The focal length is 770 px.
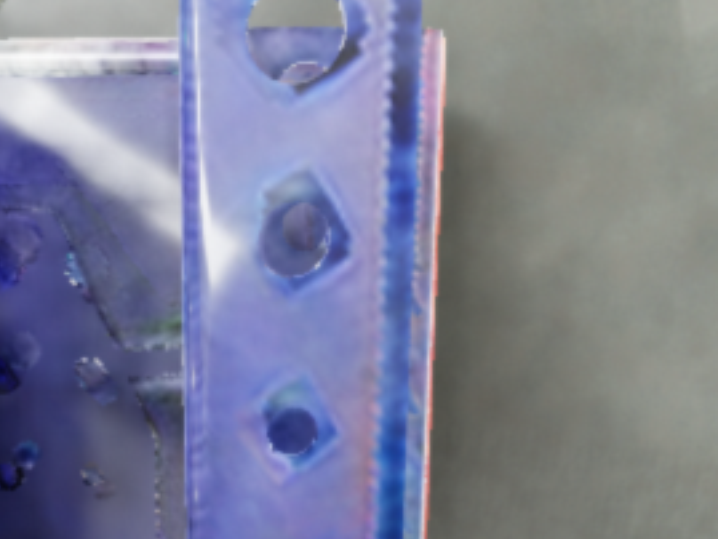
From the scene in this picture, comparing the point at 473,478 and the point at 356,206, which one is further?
the point at 473,478

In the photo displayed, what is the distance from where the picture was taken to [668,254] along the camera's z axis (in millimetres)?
188

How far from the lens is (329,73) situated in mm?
82

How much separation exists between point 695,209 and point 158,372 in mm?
126

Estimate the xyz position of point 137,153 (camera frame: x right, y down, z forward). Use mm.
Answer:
(-45, -24, 155)

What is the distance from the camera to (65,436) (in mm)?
157

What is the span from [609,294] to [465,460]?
0.05 m

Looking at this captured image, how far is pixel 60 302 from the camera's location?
0.507 ft

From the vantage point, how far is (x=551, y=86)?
179mm

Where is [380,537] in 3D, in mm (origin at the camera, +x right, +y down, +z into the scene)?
(2, 31, 87)

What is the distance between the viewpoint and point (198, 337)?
0.08 m

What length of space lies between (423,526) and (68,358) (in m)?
0.08

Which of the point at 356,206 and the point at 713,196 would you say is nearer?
the point at 356,206

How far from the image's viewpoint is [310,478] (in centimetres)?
8.5

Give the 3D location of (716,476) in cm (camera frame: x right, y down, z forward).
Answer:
(8.5, 5.1, 19.7)

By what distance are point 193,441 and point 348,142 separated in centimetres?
3.7

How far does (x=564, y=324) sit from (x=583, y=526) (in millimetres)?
51

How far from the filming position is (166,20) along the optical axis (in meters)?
0.17

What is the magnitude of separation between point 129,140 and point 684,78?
12.1 centimetres

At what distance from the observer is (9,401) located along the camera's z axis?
15.5 cm
